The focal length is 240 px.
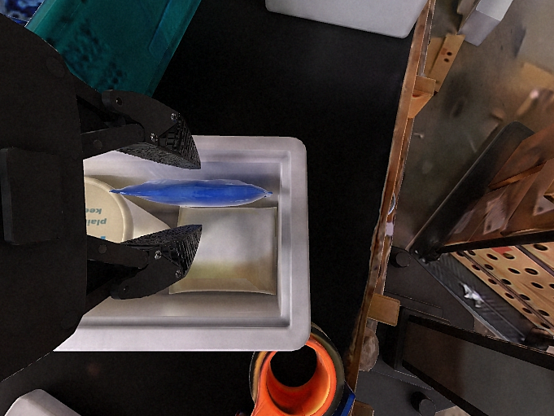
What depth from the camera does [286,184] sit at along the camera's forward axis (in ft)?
0.643

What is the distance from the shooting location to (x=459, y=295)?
942 millimetres

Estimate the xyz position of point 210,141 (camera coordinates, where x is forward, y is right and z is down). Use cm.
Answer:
(19.7, -5.4, -5.4)

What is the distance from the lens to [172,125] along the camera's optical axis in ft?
0.463

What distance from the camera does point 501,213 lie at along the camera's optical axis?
81.1 centimetres

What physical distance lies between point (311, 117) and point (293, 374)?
38.4 centimetres

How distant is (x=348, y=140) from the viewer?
15.76 inches

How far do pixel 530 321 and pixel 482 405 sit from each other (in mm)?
809

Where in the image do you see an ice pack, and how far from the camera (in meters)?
(206, 198), 0.185 meters

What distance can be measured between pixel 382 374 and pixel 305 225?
2.779 feet

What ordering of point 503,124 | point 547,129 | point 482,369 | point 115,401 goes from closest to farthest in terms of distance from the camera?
point 115,401
point 482,369
point 547,129
point 503,124

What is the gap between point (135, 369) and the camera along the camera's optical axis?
0.310 meters

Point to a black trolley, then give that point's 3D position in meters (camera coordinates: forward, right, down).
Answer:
[499,153], at (1.116, 1.040, -0.255)

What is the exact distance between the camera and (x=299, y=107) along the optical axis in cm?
41.8

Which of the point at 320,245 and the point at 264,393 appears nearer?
the point at 264,393

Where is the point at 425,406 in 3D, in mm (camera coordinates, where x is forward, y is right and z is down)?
(698, 437, 585)

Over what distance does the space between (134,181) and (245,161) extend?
12.5 centimetres

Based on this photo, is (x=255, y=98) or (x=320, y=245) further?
(x=255, y=98)

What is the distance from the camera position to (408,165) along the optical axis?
128.5cm
